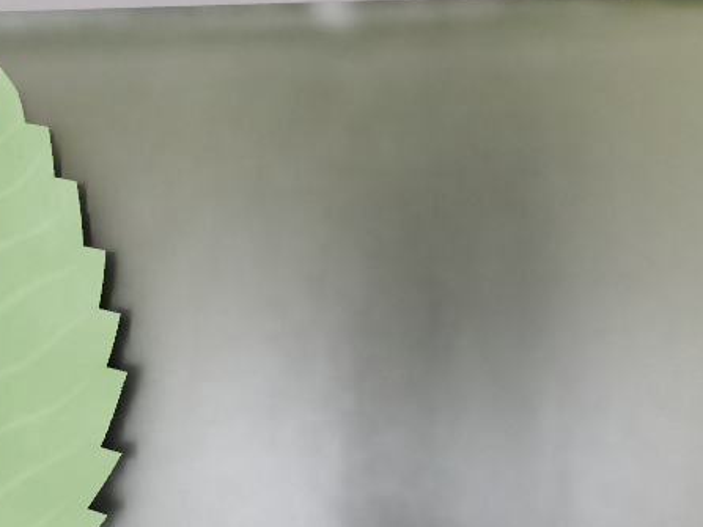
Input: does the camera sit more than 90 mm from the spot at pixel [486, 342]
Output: Yes
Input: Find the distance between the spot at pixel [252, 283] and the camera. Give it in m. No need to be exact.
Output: ~0.15 m
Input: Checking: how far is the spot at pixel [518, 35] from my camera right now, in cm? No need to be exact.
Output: ~16 cm
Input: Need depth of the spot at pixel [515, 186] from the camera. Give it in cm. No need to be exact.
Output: ~15 cm
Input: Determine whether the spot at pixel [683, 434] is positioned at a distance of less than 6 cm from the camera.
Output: No
